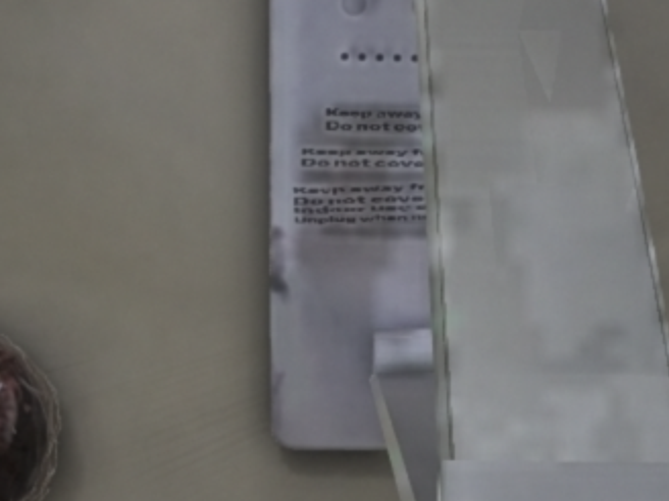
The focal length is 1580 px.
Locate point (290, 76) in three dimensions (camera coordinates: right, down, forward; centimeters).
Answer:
(-1.5, -6.0, 54.8)

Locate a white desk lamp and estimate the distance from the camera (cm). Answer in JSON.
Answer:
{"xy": [517, 341], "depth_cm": 22.5}

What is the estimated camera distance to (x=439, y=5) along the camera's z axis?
0.283 metres

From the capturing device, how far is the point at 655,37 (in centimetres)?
56.3

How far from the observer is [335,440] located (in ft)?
1.868

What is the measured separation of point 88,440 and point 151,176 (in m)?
0.103

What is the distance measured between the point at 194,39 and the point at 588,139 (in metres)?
0.325

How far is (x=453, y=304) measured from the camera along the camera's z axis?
0.230m

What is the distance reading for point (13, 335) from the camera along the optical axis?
58.1 cm

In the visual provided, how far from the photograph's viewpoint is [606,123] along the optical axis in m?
0.260

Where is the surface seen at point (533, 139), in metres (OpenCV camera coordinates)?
(0.032, -0.018, 0.257)

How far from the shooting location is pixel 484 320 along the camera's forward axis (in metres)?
0.227

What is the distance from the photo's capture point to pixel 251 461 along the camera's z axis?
1.932 feet
